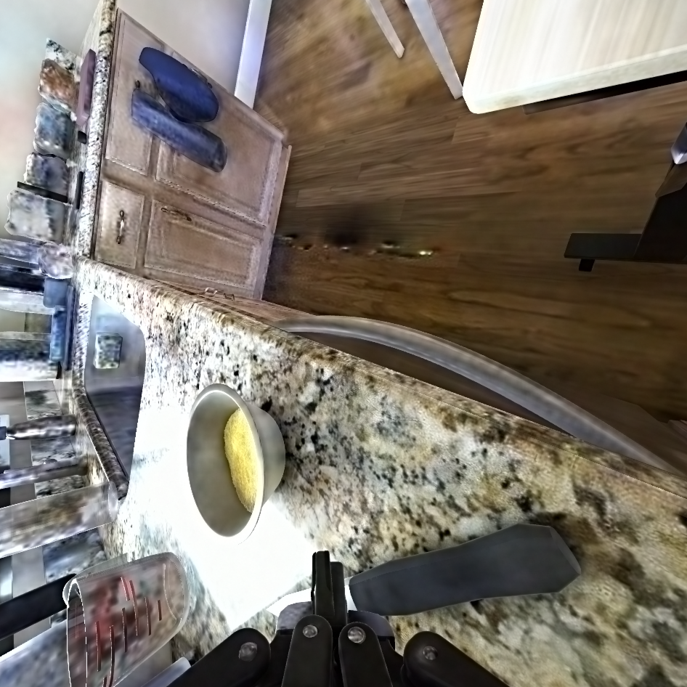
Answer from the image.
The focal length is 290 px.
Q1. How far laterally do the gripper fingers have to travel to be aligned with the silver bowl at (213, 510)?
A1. 10.5 centimeters to the left

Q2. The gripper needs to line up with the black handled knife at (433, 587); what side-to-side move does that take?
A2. 5.9 centimeters to the right

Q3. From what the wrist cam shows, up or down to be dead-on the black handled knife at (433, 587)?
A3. down

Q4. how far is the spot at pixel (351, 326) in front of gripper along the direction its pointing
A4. 21.1 centimeters

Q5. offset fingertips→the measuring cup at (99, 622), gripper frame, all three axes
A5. 23.5 centimeters to the left, 17.3 centimeters down, 19.0 centimeters forward

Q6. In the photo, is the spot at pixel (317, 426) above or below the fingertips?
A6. above

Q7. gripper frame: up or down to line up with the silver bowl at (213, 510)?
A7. down

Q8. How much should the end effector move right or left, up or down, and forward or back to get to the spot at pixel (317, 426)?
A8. 0.5 centimeters to the left, 4.3 centimeters up, 11.5 centimeters forward

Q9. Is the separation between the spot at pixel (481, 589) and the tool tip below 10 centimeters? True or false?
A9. true

